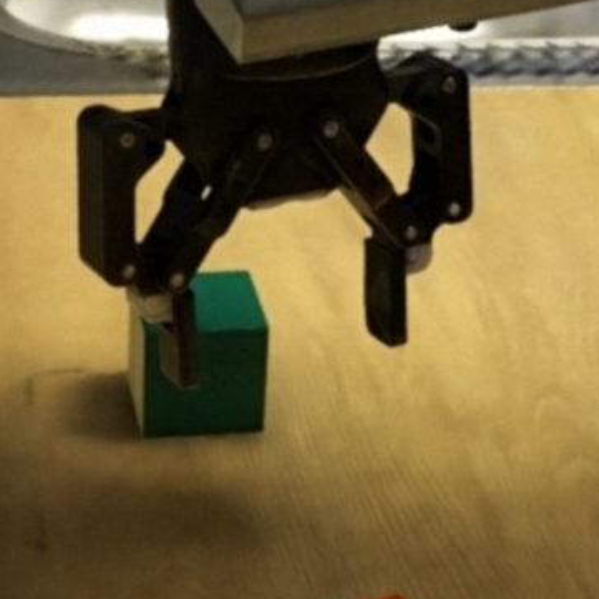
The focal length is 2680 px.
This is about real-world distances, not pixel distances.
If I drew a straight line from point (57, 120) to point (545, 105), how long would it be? 10.1 inches
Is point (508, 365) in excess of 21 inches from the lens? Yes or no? yes
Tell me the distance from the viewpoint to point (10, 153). 51.9 inches
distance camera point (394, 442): 43.1 inches
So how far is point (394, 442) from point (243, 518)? 3.4 inches
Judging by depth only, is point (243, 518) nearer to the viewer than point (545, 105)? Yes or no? yes
